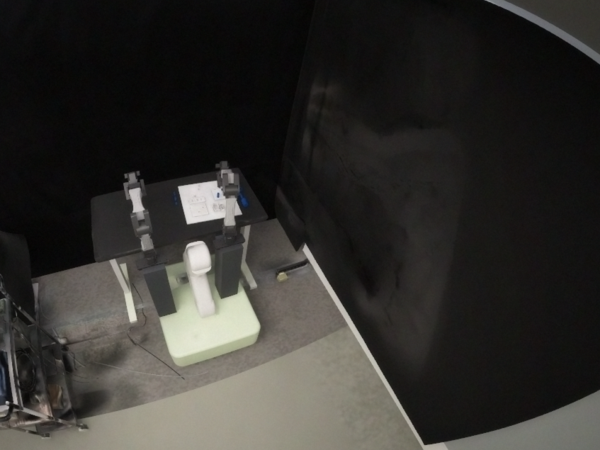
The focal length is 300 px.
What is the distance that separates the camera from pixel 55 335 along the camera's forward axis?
1834 mm

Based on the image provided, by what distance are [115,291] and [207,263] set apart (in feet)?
4.266

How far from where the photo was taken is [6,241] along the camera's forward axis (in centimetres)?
149.6

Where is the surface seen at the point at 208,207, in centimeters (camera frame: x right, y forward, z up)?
(-62.8, 198.3, 12.2)

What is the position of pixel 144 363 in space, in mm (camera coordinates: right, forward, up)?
(-1225, 1972, -1121)

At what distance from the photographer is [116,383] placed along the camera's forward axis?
1.787m

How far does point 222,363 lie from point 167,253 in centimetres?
121.9

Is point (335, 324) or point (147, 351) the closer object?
point (147, 351)

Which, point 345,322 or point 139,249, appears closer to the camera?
point 139,249

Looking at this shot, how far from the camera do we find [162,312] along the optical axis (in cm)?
192.8

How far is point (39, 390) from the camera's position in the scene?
1.125 metres

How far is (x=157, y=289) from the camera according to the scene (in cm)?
170.2

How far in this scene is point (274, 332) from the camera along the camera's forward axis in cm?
246.3

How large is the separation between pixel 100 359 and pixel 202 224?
57.80 inches

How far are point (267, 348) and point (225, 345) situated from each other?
46.0 cm

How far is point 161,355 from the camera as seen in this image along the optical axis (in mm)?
2066

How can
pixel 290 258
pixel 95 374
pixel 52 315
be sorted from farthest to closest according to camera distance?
pixel 290 258 → pixel 52 315 → pixel 95 374
